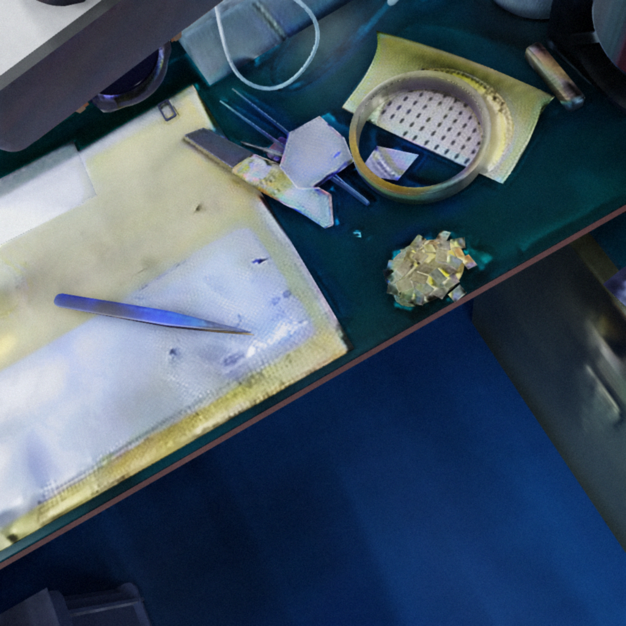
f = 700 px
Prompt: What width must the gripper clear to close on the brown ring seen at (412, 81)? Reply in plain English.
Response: I'd say 8.7 cm.

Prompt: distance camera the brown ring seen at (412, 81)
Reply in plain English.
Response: I'd say 45.4 cm.

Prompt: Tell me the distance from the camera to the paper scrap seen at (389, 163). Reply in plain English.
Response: The camera is 45.0 cm from the paper scrap seen at (389, 163).

